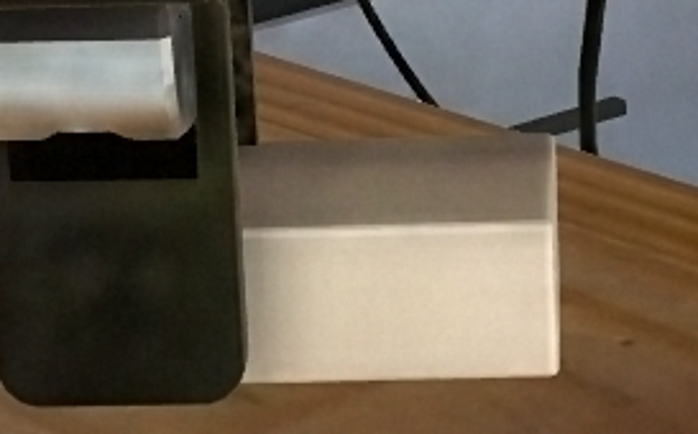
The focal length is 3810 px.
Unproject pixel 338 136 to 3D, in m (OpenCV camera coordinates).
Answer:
(-0.002, -0.014, 0.641)

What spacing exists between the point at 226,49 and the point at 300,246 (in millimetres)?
21

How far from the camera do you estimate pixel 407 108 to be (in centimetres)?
65.2

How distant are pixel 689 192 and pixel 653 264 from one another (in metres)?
0.030

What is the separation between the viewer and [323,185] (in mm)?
341

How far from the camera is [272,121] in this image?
65.1 centimetres

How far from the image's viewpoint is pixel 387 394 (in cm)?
53.9

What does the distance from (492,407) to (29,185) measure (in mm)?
215

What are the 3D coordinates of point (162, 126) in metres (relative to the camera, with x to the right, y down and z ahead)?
(-0.015, -0.007, 0.311)

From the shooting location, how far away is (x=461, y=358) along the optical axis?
0.334 meters

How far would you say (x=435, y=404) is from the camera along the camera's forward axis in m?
0.535

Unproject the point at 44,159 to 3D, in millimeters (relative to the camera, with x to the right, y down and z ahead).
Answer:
(-26, -5, 329)

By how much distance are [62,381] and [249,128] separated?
0.114 feet

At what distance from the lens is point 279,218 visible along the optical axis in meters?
0.334

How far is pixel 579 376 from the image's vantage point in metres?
0.540

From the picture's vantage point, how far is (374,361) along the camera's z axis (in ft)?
1.099
